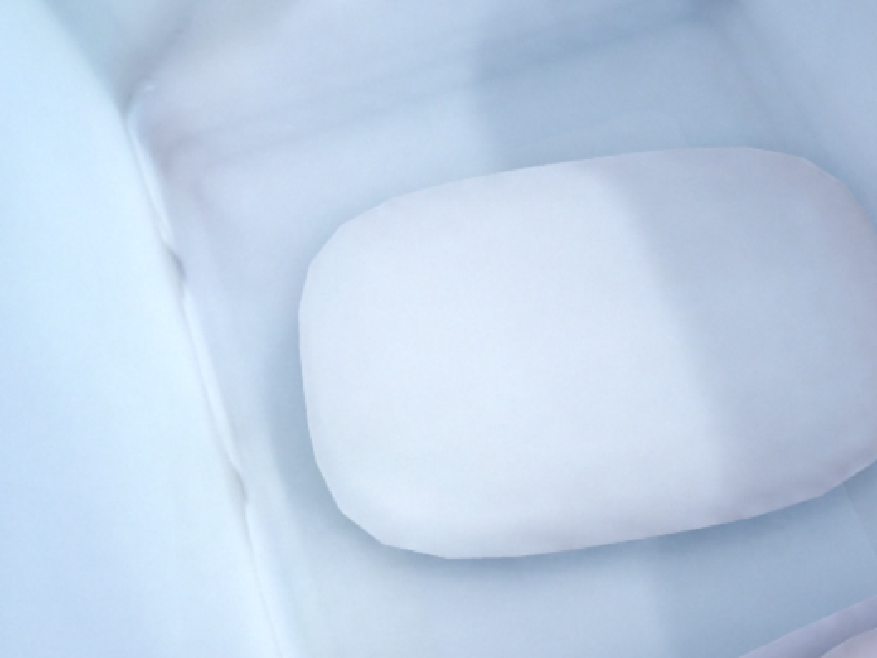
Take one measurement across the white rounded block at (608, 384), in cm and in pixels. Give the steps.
Physical size ≈ 12.5 cm
Edges: (571, 161), (634, 539)
Size in the image = √((634 − 571)² + (539 − 161)²) = 383 px
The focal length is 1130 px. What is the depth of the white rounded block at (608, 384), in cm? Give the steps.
Distance from the camera = focal length × physical size ÷ size in the image = 1130 × 12.5 ÷ 383 = 36.9 cm
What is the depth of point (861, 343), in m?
0.351
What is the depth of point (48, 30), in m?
0.325
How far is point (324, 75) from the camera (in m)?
0.420
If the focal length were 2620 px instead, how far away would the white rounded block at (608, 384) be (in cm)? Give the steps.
Distance from the camera = focal length × physical size ÷ size in the image = 2620 × 12.5 ÷ 383 = 85.5 cm
